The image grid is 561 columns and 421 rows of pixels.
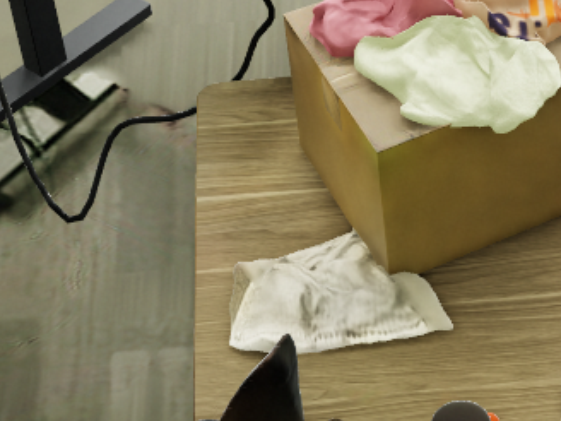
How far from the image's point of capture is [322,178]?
367.2 centimetres

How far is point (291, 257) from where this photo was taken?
11.550 feet

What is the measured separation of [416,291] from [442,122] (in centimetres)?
26.6

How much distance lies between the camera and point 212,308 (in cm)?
349.3

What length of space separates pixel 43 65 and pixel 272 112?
4.239 ft

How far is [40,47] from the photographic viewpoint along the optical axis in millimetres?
4968

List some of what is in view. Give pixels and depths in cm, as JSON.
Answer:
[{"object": "cardboard box", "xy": [501, 182], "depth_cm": 346.0}, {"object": "black wedge", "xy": [274, 397], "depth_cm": 320.0}, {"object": "white cloth", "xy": [329, 307], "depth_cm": 343.9}]

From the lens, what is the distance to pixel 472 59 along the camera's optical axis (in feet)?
11.208

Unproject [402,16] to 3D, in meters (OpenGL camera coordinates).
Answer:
(0.179, 0.285, -3.473)

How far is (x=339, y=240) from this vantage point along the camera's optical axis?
11.664 ft

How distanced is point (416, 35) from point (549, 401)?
576 millimetres

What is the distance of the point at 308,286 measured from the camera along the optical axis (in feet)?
11.359

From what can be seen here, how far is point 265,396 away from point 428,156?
0.434 m

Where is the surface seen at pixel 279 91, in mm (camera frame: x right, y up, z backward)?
(-1, 192, -3846)

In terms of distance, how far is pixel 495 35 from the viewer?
11.265 ft
